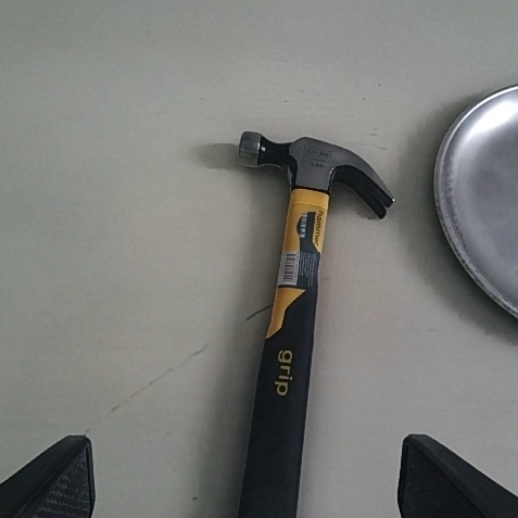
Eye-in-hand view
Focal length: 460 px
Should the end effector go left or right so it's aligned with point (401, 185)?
Right.
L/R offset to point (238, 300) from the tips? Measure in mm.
Left: 4 mm.
